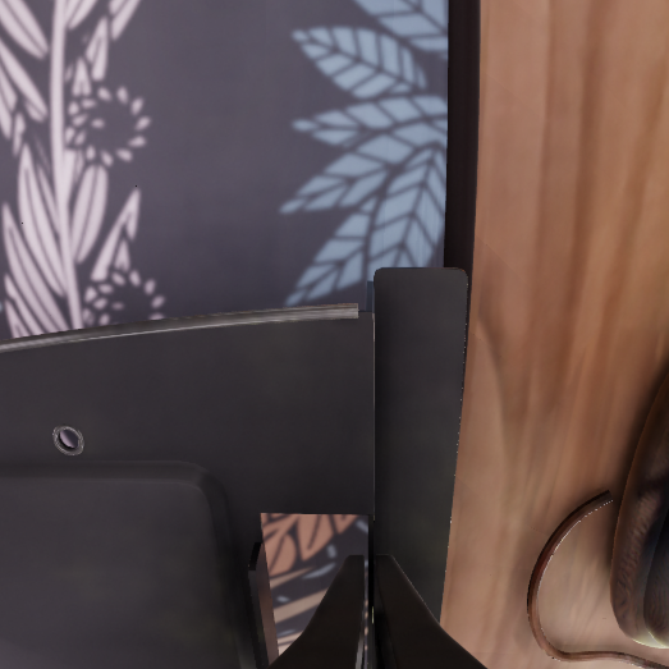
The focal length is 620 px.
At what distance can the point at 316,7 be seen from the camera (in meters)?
0.12

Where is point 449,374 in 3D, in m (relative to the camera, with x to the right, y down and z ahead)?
(0.019, 0.006, 0.100)

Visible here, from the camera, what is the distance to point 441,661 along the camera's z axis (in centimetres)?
6.5

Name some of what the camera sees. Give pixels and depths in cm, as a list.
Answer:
- black drive bracket [109,650]: 10.6 cm

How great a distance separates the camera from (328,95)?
126 millimetres

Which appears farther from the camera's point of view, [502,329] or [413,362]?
[502,329]

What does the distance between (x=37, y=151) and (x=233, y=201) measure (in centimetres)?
4.7

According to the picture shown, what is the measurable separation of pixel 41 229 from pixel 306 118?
0.213 feet

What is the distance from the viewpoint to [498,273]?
14.4 cm

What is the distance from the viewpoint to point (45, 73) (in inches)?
4.76

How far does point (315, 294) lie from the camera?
14.2 centimetres

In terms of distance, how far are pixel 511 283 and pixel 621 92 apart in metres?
0.05

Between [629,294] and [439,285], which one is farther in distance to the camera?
[629,294]

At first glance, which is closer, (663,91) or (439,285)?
(439,285)

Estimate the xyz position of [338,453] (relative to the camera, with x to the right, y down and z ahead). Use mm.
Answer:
(1, 17, 90)

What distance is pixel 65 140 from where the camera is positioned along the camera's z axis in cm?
12.7

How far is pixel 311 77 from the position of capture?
125 mm

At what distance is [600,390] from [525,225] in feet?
0.16
